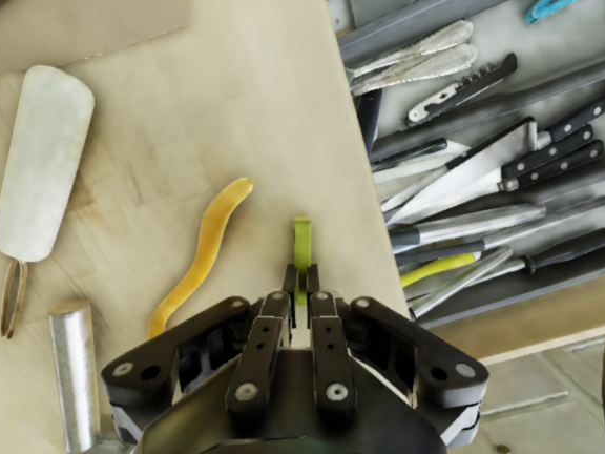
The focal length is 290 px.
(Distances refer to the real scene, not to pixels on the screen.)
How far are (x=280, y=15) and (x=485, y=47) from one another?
0.897ft

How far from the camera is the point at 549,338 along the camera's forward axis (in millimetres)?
310

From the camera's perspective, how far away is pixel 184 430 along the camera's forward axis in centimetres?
7.9

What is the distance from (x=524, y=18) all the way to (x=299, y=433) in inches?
16.10

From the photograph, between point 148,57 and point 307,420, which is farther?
point 148,57

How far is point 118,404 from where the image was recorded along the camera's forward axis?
0.095 meters

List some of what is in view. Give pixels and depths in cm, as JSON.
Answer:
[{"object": "metal utensil", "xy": [516, 230], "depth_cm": 33.3}, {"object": "knife", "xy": [487, 161], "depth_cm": 32.0}]

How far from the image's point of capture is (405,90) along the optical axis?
12.51 inches

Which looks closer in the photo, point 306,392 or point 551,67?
point 306,392

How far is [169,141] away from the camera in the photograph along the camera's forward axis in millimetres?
165

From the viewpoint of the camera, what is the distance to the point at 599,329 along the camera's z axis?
30.2 cm

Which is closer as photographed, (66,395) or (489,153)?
(66,395)

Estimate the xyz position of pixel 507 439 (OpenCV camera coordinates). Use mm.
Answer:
(487, 503, 667)

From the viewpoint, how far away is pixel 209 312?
126 millimetres

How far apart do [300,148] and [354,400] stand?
4.95 inches

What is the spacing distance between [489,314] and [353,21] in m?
0.392

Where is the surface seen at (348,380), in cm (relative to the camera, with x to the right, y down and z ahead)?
(1.4, 4.5, 8.5)

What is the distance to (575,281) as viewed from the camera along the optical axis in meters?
0.337
